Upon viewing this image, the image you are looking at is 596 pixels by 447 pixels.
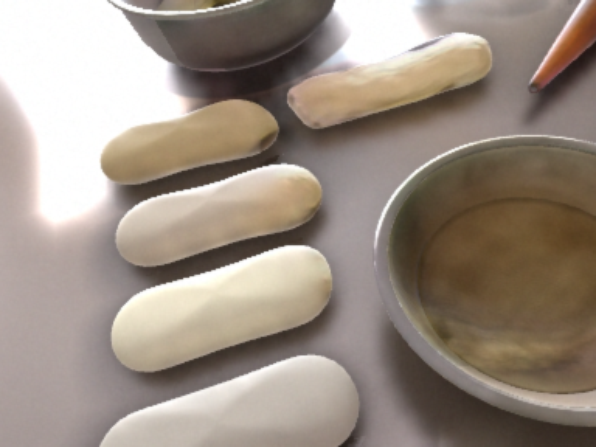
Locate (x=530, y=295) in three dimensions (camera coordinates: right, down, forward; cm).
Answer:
(12.5, 3.9, 29.3)

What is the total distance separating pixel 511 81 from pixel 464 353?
23.9 centimetres

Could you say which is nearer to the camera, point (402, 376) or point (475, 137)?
point (402, 376)

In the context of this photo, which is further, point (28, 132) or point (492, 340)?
point (28, 132)

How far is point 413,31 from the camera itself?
47.3cm

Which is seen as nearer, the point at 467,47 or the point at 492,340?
the point at 492,340

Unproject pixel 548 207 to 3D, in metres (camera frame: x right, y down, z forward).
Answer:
(0.144, -0.009, 0.313)

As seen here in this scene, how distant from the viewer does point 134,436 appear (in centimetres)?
26.0

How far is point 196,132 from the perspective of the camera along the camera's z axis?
393 millimetres

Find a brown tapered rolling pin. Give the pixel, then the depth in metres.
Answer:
(581, 38), 0.397 metres

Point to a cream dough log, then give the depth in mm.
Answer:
(191, 218), 342 mm

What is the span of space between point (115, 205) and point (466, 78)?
0.28 meters

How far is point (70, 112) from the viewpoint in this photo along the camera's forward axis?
481mm

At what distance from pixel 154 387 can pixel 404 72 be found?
28.1 centimetres

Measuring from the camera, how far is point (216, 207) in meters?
0.34

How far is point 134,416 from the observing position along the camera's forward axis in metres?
0.27

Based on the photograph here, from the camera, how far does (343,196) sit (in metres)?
0.37

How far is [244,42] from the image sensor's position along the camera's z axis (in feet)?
1.42

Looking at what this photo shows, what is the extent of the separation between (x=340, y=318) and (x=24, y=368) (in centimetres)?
19.8
